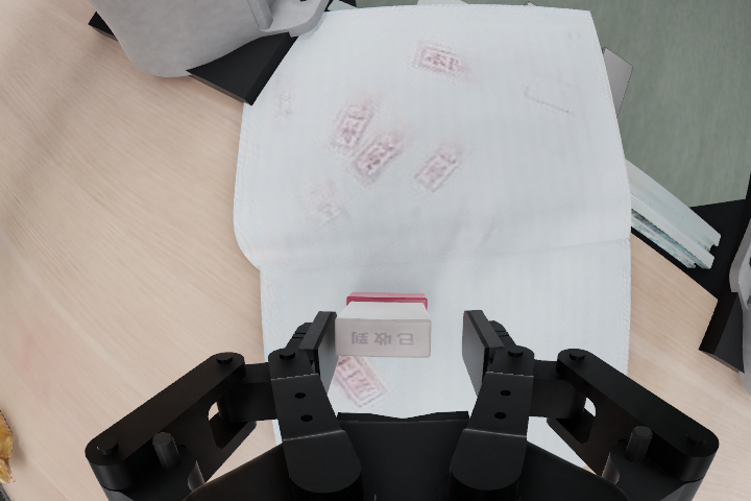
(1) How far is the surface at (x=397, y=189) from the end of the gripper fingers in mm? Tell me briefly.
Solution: Looks like 77 mm.
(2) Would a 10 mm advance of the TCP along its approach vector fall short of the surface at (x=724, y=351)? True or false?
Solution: True.
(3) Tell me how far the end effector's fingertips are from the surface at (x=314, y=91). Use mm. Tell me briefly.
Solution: roughly 138 mm
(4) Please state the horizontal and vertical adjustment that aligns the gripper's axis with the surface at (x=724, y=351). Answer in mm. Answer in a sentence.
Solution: Move the gripper 218 mm to the right and 47 mm down.
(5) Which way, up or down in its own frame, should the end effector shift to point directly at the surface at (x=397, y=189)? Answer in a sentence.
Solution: It's up.
